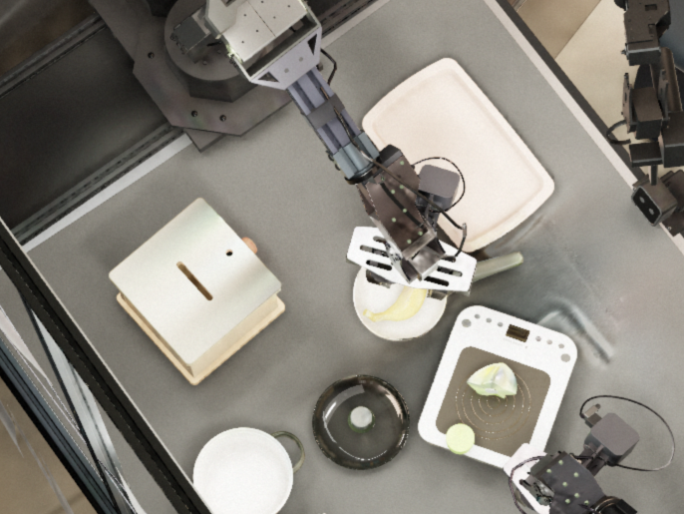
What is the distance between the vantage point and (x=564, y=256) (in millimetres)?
3785

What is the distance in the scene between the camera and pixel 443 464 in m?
3.72

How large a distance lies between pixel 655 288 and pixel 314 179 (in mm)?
433

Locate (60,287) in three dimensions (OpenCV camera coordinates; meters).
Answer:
(-0.340, 0.037, 3.787)

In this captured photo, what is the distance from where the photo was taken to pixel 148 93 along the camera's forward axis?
3821 mm

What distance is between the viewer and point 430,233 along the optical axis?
352.9cm

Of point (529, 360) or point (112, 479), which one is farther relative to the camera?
point (529, 360)

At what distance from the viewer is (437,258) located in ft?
11.70

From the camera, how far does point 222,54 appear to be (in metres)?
3.75

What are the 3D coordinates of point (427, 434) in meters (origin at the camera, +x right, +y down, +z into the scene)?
(0.100, 0.208, 3.692)

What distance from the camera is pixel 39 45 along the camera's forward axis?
399.3 centimetres

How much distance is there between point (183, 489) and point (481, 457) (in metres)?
1.31

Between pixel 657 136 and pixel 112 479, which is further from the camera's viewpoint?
pixel 657 136

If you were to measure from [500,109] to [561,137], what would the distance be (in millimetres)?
83

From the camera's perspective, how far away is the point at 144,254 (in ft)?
12.08

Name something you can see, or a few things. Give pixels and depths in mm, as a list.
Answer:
- wooden box (205,292): 3765 mm
- white pot (232,474): 3716 mm
- black pot lid (353,423): 3699 mm

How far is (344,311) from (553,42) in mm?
911
